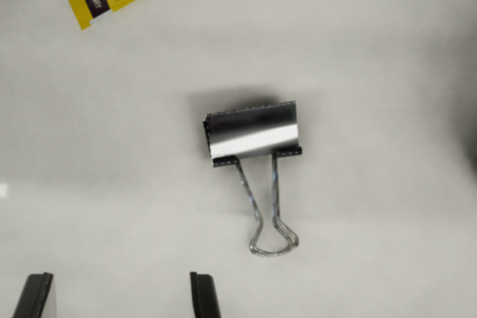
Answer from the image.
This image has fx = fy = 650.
Cam view up-or-down from the gripper's centerline for the black binder clip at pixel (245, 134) = Up
gripper-frame up/down to the spot at pixel (286, 115) = Up by 39 millimetres
lens-to-black binder clip distance = 237 millimetres
the black binder clip horizontal offset from tool tip = Right by 43 millimetres
the spot at pixel (286, 115) approach-axis distance ahead of gripper = 69 millimetres
left or right from the jaws to the spot at pixel (286, 115) = Right
